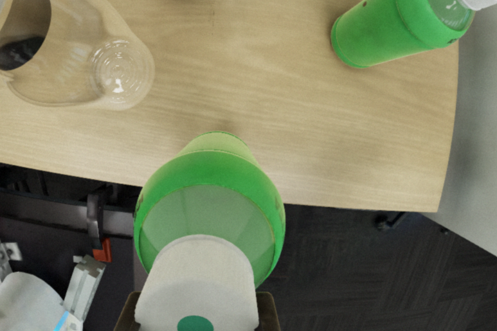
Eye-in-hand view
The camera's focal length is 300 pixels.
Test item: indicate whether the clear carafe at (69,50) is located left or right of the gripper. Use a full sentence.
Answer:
The clear carafe at (69,50) lies to the gripper's left.
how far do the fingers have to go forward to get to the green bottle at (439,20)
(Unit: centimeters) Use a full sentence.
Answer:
The forward distance from the fingertips along the approach axis to the green bottle at (439,20) is 8.2 cm.
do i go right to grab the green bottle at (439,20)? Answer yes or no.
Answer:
Yes
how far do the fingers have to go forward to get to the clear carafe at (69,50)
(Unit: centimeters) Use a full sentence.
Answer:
Moving straight along its axis, the tool tip reaches the level of the clear carafe at (69,50) after 7.4 cm.
